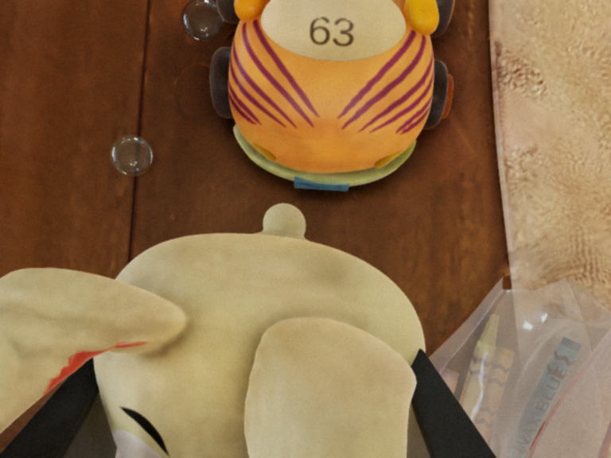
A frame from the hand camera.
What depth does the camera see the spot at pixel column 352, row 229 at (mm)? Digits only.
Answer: 253
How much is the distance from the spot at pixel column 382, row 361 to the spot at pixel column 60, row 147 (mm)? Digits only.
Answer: 230
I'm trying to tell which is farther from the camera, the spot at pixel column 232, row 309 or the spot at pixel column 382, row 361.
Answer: spot at pixel column 232, row 309
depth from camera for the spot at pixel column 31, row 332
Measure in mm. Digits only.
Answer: 62
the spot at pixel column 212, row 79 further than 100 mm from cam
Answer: Yes
